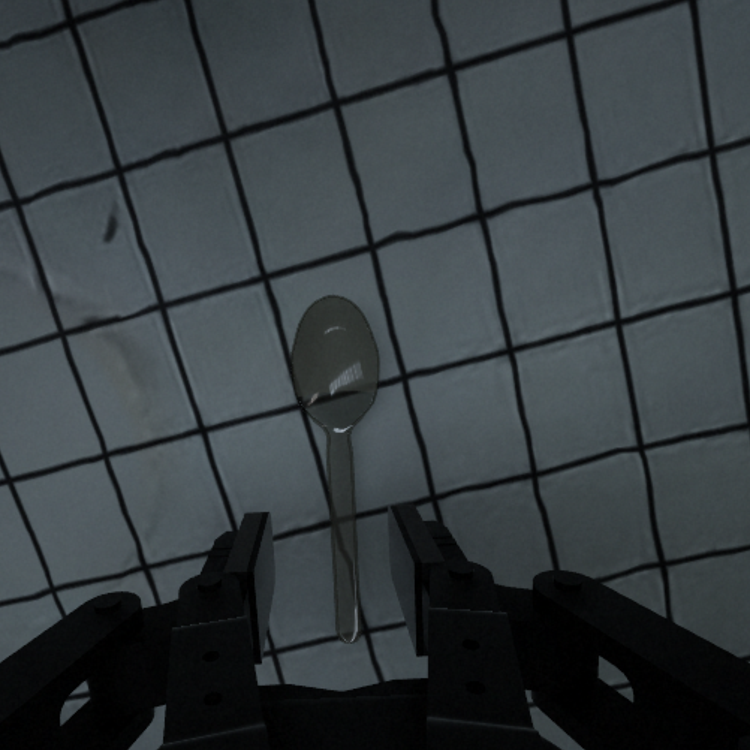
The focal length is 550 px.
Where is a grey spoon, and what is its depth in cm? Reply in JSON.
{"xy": [337, 370], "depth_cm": 19.5}
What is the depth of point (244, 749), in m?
0.060
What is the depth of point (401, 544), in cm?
13.2
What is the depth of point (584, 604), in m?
0.096
